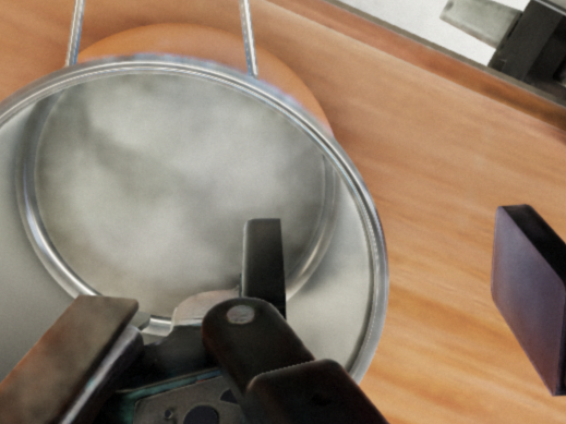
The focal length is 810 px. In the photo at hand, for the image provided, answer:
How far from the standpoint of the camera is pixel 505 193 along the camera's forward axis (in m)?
0.236

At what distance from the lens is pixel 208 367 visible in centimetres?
12.0

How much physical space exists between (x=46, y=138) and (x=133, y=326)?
116 mm

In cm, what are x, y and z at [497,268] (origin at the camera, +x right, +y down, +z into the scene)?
(4.5, 1.2, 16.9)

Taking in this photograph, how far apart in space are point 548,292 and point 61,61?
0.459 ft

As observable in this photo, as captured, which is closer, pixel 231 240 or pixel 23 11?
pixel 23 11

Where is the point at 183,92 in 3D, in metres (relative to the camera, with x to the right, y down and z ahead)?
(-0.027, -0.032, 0.217)

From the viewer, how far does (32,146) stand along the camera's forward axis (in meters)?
0.221

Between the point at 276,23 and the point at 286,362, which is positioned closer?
the point at 286,362

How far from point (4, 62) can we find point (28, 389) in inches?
5.46

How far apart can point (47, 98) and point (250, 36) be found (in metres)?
0.080

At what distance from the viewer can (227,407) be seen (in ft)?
0.399

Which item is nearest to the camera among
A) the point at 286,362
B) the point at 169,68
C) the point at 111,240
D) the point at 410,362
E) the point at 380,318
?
the point at 286,362

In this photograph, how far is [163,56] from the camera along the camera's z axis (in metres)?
0.150

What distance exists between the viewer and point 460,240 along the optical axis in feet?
0.789

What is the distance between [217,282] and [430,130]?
75 mm

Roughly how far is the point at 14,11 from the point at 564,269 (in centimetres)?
15.2

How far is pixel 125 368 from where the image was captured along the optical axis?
4.42 inches

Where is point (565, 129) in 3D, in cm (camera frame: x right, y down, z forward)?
(7.9, -2.3, 22.9)

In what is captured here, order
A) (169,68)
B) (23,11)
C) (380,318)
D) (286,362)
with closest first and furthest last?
1. (286,362)
2. (169,68)
3. (380,318)
4. (23,11)

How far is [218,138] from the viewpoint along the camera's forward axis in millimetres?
223

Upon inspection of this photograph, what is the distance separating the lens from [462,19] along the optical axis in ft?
1.311

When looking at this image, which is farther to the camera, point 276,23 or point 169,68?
point 276,23
